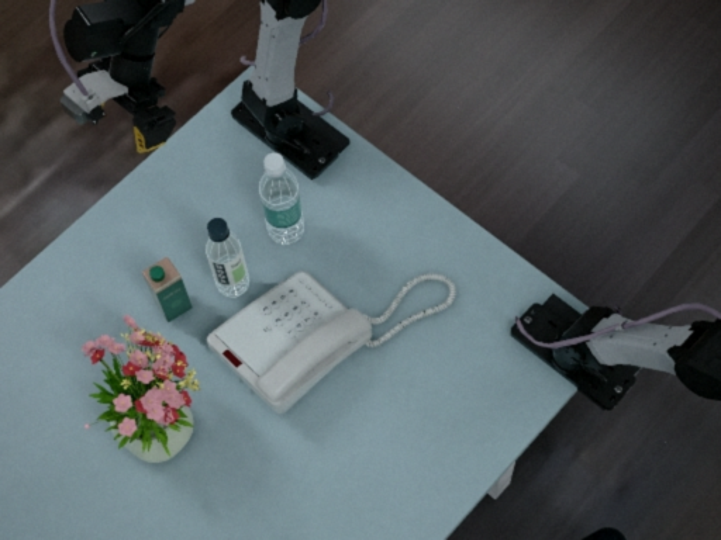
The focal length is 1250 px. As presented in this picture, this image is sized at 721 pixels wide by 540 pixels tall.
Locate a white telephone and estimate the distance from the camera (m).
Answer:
(331, 339), 1.900 m

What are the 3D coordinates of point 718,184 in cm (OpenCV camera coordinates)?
(83.9, -20.0, 292.6)

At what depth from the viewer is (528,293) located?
2.01m

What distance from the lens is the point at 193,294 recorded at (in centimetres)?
202.8

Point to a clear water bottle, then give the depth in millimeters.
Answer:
[279,206], 1936 millimeters

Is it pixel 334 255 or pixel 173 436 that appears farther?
pixel 334 255

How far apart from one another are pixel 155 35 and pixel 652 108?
5.466ft

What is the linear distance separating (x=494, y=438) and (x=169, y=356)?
1.664 ft

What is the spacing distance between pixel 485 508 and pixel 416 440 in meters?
0.76

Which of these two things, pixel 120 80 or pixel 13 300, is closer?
pixel 120 80

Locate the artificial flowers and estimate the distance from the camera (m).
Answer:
(145, 391), 1.834 m

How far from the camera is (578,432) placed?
266.9cm

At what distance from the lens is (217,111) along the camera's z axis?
218.4 centimetres

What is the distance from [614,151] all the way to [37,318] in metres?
1.52

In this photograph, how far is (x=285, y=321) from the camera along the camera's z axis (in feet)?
6.38

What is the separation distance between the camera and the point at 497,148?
117.74 inches

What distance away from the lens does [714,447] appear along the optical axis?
264.4 centimetres

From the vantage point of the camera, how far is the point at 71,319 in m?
2.02

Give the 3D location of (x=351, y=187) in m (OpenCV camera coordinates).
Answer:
(-0.015, -0.139, 2.107)

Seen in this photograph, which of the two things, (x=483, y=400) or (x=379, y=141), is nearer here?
(x=483, y=400)
